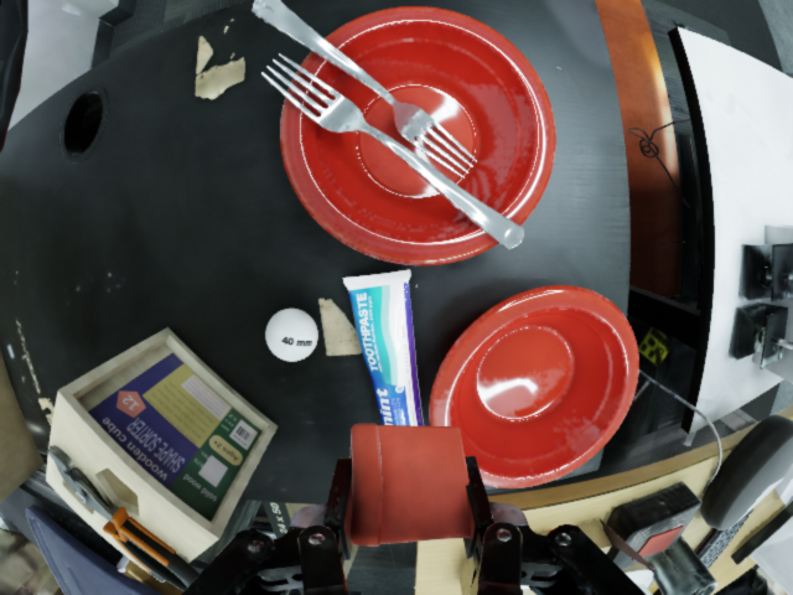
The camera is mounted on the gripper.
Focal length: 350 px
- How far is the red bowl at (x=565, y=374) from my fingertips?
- 21.0 centimetres.
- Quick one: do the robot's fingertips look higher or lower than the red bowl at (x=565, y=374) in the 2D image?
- Lower.
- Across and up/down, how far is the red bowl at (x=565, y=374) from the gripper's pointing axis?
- 14.8 centimetres right, 3.6 centimetres down.
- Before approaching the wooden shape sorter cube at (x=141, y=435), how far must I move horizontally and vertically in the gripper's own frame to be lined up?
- 18.0 centimetres left, 3.4 centimetres down.
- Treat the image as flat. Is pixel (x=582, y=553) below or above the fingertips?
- Below.
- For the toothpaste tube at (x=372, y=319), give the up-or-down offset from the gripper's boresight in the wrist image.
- 2.5 centimetres up.
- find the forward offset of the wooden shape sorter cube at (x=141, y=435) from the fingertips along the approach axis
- 4.1 centimetres.
